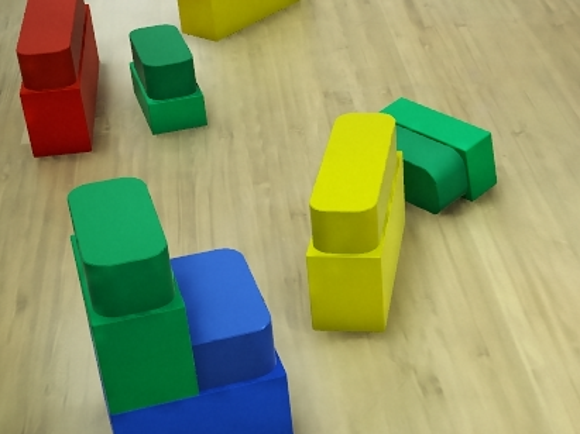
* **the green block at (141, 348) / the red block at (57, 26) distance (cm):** 33
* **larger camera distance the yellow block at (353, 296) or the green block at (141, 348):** yellow block
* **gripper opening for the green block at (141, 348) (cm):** 3
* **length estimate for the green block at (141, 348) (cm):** 8
